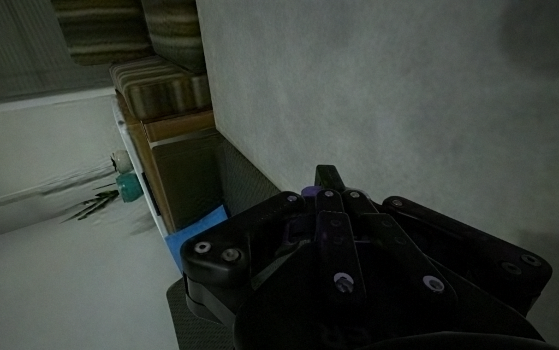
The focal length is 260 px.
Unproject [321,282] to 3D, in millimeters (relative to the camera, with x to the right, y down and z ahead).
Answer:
(12, 30, 73)

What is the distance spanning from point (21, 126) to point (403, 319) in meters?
1.985

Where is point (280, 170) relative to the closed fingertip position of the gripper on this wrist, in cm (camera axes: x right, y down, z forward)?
(-2.7, -0.9, 30.5)

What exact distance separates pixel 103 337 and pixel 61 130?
1.153 m

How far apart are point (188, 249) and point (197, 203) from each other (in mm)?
980

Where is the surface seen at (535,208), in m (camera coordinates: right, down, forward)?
(0.169, 0.022, 0.173)

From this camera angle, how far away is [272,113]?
43.6cm

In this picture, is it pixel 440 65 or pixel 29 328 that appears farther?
pixel 29 328

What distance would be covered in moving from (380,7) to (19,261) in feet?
6.668

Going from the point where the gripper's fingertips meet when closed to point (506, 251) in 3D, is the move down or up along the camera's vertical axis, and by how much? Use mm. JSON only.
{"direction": "down", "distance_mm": 25}

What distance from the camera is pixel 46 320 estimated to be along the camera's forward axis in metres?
1.170

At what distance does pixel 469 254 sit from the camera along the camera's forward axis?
9.7 cm

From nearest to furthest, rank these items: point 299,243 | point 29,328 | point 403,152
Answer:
point 299,243 → point 403,152 → point 29,328

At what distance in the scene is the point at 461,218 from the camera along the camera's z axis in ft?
0.713

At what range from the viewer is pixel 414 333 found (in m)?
0.066

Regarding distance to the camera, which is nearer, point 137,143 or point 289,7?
point 289,7

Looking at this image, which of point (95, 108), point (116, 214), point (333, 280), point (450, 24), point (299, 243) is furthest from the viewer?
point (116, 214)

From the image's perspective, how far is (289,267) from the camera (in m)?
0.083

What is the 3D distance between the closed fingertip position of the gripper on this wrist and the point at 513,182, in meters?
0.131

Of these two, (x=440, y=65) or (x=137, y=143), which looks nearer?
(x=440, y=65)

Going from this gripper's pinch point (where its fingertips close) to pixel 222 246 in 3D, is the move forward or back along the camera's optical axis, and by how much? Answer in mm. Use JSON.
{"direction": "back", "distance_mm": 84}

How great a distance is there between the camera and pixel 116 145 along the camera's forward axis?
171.4 centimetres

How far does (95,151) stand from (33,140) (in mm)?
290

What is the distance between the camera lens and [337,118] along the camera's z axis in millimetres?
307

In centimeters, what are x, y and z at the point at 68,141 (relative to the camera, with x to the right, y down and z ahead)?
(-125.8, -20.0, 156.2)

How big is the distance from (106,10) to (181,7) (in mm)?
533

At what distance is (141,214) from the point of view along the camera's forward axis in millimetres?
1734
